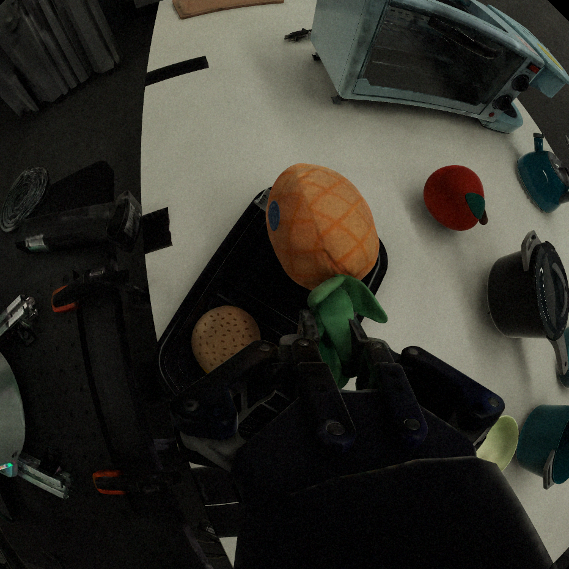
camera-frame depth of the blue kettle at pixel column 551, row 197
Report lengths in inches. around 12.2 inches
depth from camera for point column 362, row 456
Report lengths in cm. around 6.7 centimetres
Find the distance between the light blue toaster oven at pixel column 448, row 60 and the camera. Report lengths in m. around 0.229 metres
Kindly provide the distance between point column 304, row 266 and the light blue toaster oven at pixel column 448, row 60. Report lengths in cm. around 35.1 centimetres
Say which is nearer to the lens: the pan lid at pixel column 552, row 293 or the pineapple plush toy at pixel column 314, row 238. the pineapple plush toy
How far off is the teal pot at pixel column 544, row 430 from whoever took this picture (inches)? around 8.4 inches
